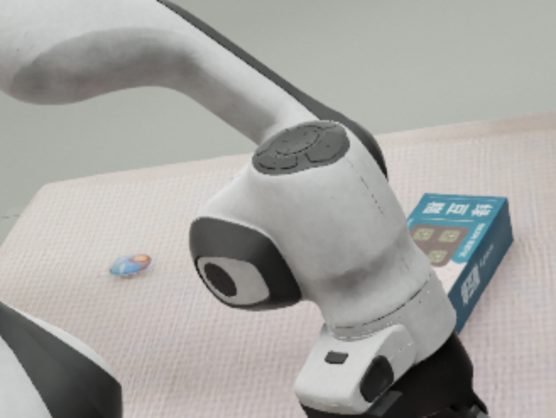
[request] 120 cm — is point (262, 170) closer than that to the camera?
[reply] yes
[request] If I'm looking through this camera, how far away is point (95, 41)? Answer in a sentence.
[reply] The distance from the camera to point (95, 41) is 101.1 cm.
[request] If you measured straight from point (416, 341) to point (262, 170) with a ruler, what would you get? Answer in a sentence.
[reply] From point (416, 341) to point (262, 170) it is 16.4 cm.
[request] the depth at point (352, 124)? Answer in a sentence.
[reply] The camera is separated from point (352, 124) by 105.8 cm.
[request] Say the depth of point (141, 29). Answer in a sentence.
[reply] The camera depth at point (141, 29) is 103.5 cm.
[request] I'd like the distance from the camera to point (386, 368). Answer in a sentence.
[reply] The distance from the camera to point (386, 368) is 95.2 cm.
